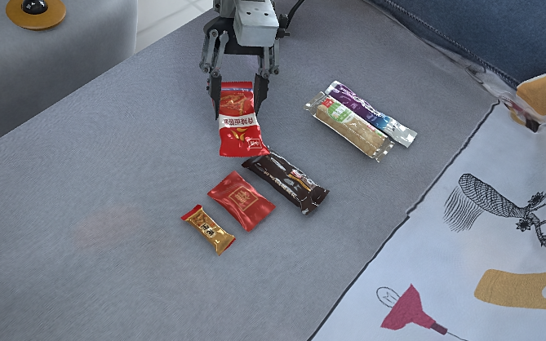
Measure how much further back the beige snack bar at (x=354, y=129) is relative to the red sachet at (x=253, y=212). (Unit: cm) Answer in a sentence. From the viewpoint, the beige snack bar at (x=354, y=129) is farther than the red sachet at (x=253, y=212) by approximately 10.0 cm.
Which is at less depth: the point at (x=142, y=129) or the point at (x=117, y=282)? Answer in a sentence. Comparing how far the point at (x=142, y=129) and the point at (x=117, y=282) are from the camera, the nearer is the point at (x=117, y=282).
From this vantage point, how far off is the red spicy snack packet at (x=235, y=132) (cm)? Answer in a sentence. The depth of the red spicy snack packet at (x=235, y=132) is 61.5 cm.
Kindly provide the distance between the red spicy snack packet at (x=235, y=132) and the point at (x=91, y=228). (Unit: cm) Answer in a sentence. As the crow flies, the red spicy snack packet at (x=235, y=132) to the point at (x=91, y=228) is 21.0 cm.
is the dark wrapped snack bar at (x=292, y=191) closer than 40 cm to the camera no
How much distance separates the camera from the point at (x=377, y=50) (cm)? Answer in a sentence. The camera sees the point at (x=377, y=50) at a depth of 89.9 cm.
